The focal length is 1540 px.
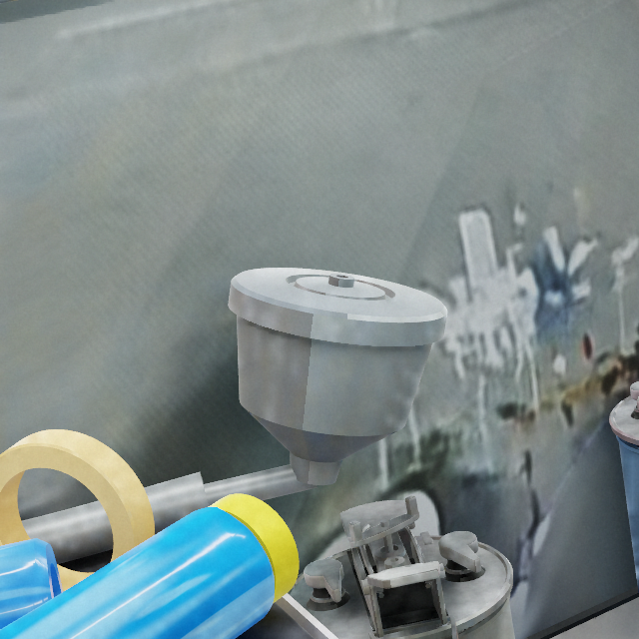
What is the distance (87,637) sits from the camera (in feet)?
1.780

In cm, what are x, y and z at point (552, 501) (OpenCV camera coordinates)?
(14.4, 11.3, 95.2)

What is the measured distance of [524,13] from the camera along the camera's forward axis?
89.1cm

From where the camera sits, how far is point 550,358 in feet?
3.071

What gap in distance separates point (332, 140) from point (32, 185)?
0.173 m

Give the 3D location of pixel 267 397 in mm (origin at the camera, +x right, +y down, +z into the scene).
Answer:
(-24, 35, 696)

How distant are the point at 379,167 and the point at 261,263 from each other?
0.090 m

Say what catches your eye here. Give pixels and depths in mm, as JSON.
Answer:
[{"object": "grey spray gun cup", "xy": [321, 333], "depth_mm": 670}]

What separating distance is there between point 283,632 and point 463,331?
0.318 m

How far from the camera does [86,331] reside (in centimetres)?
78.2

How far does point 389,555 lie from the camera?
741mm

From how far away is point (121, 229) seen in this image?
784 mm

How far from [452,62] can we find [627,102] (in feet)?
0.433

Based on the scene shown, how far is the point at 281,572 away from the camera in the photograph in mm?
621

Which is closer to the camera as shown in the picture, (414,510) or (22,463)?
(22,463)

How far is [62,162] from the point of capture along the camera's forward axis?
0.763 metres

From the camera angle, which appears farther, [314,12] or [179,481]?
[314,12]

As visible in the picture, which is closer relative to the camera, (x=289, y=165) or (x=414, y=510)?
(x=414, y=510)
